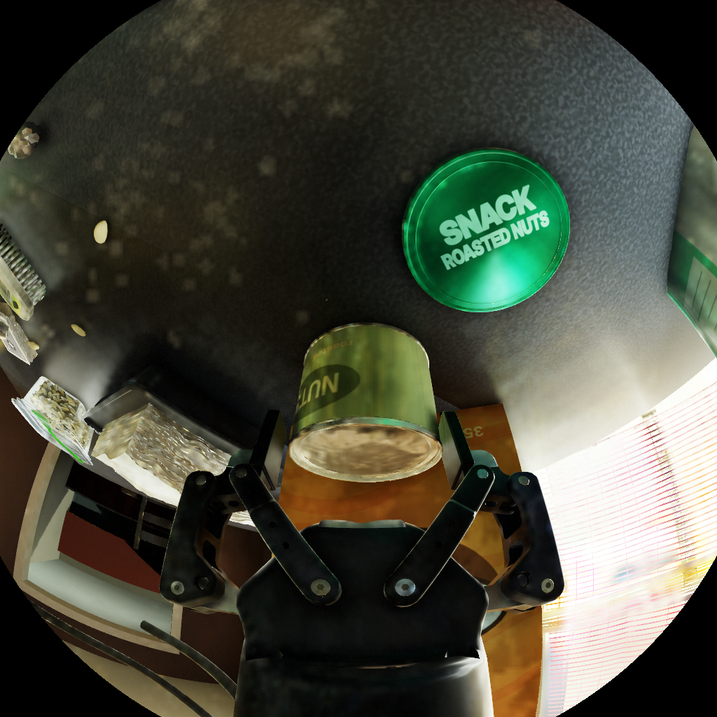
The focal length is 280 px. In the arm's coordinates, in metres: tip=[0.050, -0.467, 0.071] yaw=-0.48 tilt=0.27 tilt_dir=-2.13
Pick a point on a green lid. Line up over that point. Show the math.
Green lid: pixel (498, 232)
Spot straight below the gripper: (362, 358)
Gap right in the picture ≈ 0.062 m
Gap up in the picture ≈ 0.093 m
Picture right, in the arm's axes = (cos(yaw), sin(yaw)) = (cos(-0.48), sin(-0.48)) = (0.887, -0.462)
Picture up, in the arm's axes = (-sin(yaw), cos(yaw)) = (0.462, 0.887)
Move = gap right × picture right + gap up × picture up = 0.062 × (0.887, -0.462) + 0.093 × (0.462, 0.887) = (0.098, 0.054) m
Goal = tip + move = (0.050, -0.467) + (0.098, 0.054) = (0.148, -0.413) m
Distance to move = √(0.098² + 0.054²) = 0.112 m
Lined up already (within 0.02 m)? 0.112 ≥ 0.02, so no
